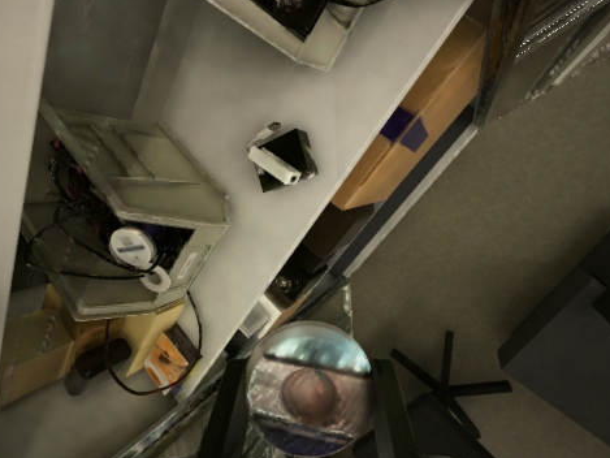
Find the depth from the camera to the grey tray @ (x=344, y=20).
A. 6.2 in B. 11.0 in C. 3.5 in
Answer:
B
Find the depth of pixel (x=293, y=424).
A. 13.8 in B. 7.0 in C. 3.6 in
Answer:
C
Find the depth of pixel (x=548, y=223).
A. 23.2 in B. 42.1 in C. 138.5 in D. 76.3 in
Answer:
B
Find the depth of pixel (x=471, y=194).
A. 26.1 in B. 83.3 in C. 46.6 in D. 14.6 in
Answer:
C
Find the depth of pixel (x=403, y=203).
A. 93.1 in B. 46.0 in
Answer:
B
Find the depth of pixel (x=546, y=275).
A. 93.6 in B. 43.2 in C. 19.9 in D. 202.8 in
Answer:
B
